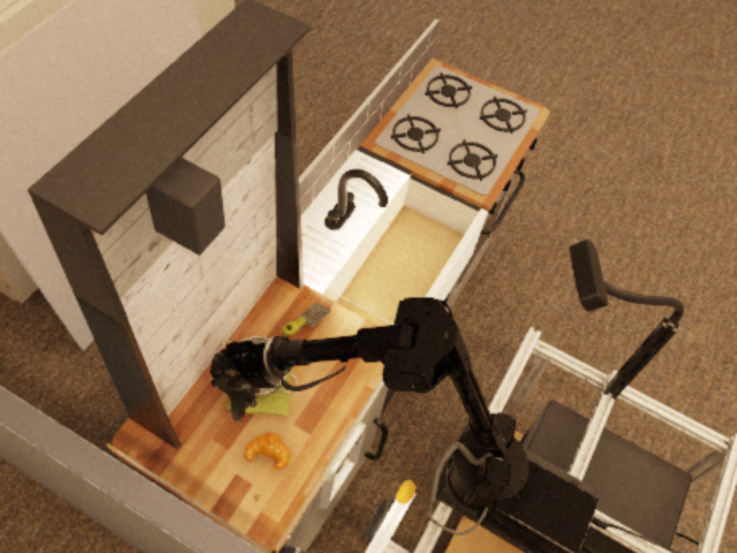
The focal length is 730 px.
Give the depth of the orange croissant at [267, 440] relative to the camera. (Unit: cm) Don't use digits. One hundred six centimetres.
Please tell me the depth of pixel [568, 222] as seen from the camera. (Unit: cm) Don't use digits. Two hundred six centimetres.
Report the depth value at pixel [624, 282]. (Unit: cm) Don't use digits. One hundred ninety-six centimetres.
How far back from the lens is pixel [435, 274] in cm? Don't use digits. One hundred thirty-nine centimetres.
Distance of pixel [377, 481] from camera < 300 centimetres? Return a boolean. True
